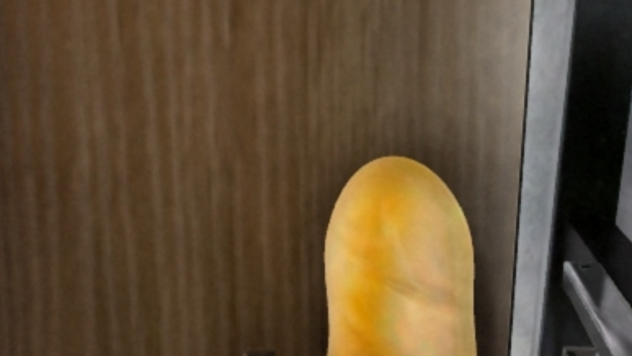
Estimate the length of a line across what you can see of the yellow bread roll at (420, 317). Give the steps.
Real size ~ 2.8 cm
Edges: (330, 323), (473, 315)
Size in pixels = sqrt((473 - 330)**2 + (323 - 315)**2) = 143 px
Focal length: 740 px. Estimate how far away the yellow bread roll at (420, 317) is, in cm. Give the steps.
Distance = focal length * real size / size in pixels = 740 * 2.8 / 143 = 14.5 cm
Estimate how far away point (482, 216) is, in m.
0.156
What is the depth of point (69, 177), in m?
0.154
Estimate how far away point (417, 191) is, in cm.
13.4
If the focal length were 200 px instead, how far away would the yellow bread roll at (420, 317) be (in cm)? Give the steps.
Distance = focal length * real size / size in pixels = 200 * 2.8 / 143 = 3.9 cm
